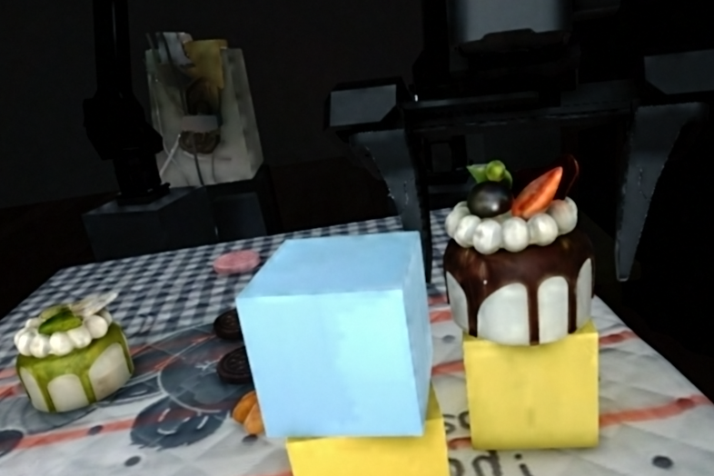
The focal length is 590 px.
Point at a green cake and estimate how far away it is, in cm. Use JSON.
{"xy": [67, 363], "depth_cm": 37.0}
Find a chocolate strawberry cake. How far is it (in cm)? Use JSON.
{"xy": [508, 234], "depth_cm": 24.9}
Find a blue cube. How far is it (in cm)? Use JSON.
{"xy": [356, 379], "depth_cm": 21.4}
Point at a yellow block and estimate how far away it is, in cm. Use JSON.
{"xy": [552, 397], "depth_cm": 27.7}
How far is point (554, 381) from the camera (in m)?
0.27
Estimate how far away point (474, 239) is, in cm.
25.6
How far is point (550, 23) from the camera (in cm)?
22.2
